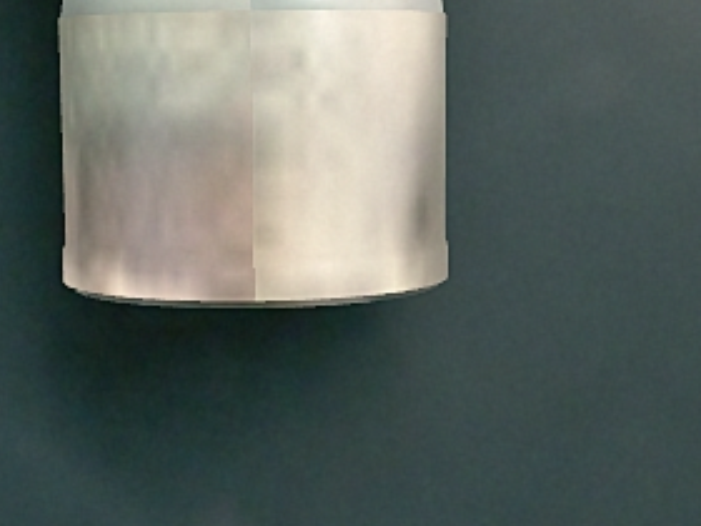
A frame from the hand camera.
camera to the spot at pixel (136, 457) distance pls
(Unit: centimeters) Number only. 25.8
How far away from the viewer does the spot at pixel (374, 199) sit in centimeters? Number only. 21.3
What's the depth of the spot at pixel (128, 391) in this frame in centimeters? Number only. 25.8
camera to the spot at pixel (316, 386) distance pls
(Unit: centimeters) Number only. 25.9
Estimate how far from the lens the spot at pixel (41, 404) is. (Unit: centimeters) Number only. 25.7
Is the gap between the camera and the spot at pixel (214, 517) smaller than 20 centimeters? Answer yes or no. no
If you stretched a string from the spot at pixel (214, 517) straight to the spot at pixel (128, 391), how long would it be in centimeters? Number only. 2.2
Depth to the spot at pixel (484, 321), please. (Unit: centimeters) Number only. 26.1
